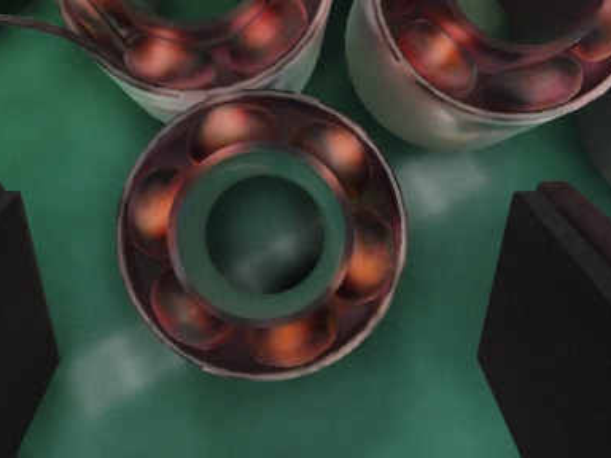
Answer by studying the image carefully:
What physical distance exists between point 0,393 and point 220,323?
0.106 ft

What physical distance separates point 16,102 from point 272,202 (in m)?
0.058

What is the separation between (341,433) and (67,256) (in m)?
0.068

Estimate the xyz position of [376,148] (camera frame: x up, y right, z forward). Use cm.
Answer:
(1.2, 1.1, 8.9)

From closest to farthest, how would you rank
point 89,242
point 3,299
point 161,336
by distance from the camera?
1. point 3,299
2. point 161,336
3. point 89,242

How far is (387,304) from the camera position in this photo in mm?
89

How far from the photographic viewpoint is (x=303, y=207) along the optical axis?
12.2 cm

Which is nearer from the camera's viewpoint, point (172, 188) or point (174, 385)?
point (172, 188)

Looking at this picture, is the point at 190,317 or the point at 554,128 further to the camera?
the point at 554,128

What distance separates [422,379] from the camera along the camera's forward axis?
0.123m

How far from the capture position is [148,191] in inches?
3.38

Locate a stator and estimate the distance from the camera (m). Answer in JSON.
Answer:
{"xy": [241, 341], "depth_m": 0.094}

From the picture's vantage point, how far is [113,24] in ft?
0.295

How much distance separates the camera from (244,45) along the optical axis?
0.289ft

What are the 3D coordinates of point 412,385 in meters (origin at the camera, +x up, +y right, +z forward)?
(-0.033, 0.022, 0.122)

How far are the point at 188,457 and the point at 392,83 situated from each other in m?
0.085

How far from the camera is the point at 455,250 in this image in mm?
123

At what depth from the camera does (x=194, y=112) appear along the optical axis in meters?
0.088
